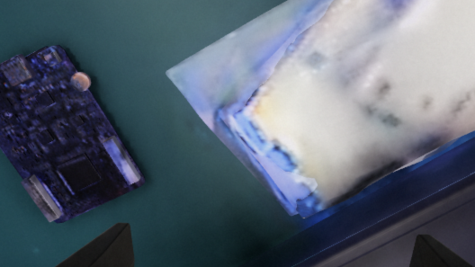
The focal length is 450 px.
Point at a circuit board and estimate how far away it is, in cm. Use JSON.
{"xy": [24, 110], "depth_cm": 16.2}
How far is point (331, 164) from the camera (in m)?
0.168
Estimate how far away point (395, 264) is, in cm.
18.8
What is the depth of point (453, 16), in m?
0.151
